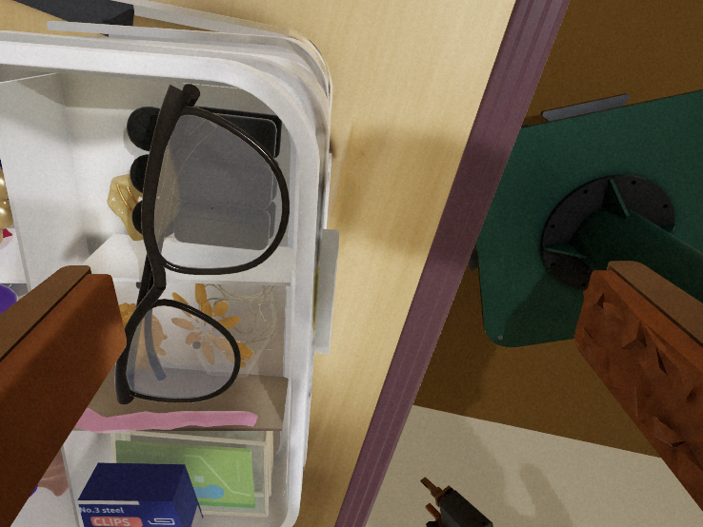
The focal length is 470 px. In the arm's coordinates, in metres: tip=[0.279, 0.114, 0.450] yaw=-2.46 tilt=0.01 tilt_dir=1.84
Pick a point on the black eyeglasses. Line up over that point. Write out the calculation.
Black eyeglasses: at (233, 167)
Spot straight below the gripper: (333, 75)
Error right in the image: about -0.032 m
Error up in the image: about -0.005 m
Image right, in the arm's axes = (cos(yaw), sin(yaw)) = (cos(-2.46), sin(-2.46)) = (-0.777, -0.630)
Image up, in the arm's axes = (-sin(yaw), cos(yaw)) = (0.630, -0.777)
Move = error right * image right + error up * image up = -0.032 * (-0.777, -0.630) + (-0.005) * (0.630, -0.777) = (0.022, 0.024) m
Goal = tip + move = (0.279, 0.114) + (0.022, 0.024) = (0.301, 0.138) m
Distance to move = sqrt(0.022^2 + 0.024^2) = 0.033 m
Lined up before the move (within 0.02 m)? 0.033 >= 0.02, so no
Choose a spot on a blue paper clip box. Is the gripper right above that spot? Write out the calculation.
Blue paper clip box: at (158, 526)
Spot straight below the gripper: (333, 75)
Error right in the image: about -0.086 m
Error up in the image: about -0.182 m
Image right, in the arm's axes = (cos(yaw), sin(yaw)) = (cos(-2.46), sin(-2.46)) = (-0.777, -0.630)
Image up, in the arm's axes = (-sin(yaw), cos(yaw)) = (0.630, -0.777)
Move = error right * image right + error up * image up = -0.086 * (-0.777, -0.630) + (-0.182) * (0.630, -0.777) = (-0.048, 0.196) m
Goal = tip + move = (0.279, 0.114) + (-0.048, 0.196) = (0.231, 0.310) m
Distance to move = sqrt((-0.048)^2 + 0.196^2) = 0.202 m
Lined up (within 0.02 m)? 0.202 >= 0.02, so no
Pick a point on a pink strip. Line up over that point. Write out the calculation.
Pink strip: at (137, 419)
Spot straight below the gripper: (333, 75)
Error right in the image: about -0.093 m
Error up in the image: about -0.128 m
Image right, in the arm's axes = (cos(yaw), sin(yaw)) = (cos(-2.46), sin(-2.46)) = (-0.777, -0.630)
Image up, in the arm's axes = (-sin(yaw), cos(yaw)) = (0.630, -0.777)
Move = error right * image right + error up * image up = -0.093 * (-0.777, -0.630) + (-0.128) * (0.630, -0.777) = (-0.008, 0.158) m
Goal = tip + move = (0.279, 0.114) + (-0.008, 0.158) = (0.271, 0.272) m
Distance to move = sqrt((-0.008)^2 + 0.158^2) = 0.158 m
Lined up before the move (within 0.02 m)? 0.158 >= 0.02, so no
